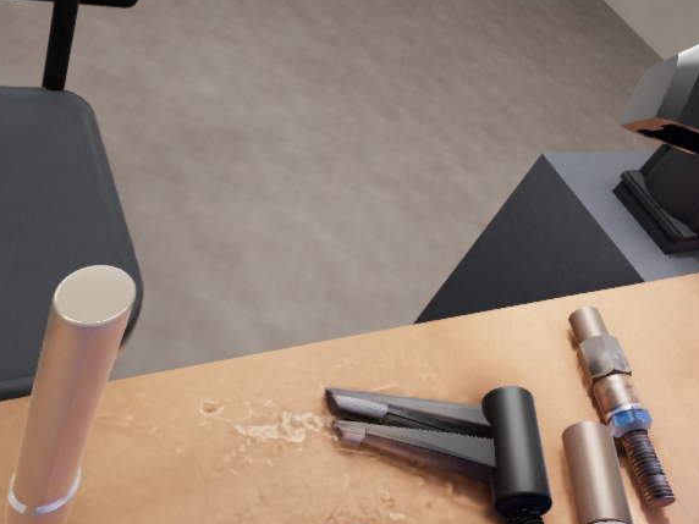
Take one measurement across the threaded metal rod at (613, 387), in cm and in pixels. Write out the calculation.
Physical span ≈ 10.8 cm
Edges: (580, 309), (665, 506)
Apparent span = √((665 − 580)² + (506 − 309)²) = 215 px
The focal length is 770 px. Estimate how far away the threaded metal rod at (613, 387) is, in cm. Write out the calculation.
Depth = focal length × physical span ÷ apparent span = 770 × 10.8 ÷ 215 = 38.7 cm
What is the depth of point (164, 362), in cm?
119.7
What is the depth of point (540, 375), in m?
0.395
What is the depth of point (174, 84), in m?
1.673
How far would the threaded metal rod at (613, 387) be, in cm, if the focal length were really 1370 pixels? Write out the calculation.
Depth = focal length × physical span ÷ apparent span = 1370 × 10.8 ÷ 215 = 68.8 cm
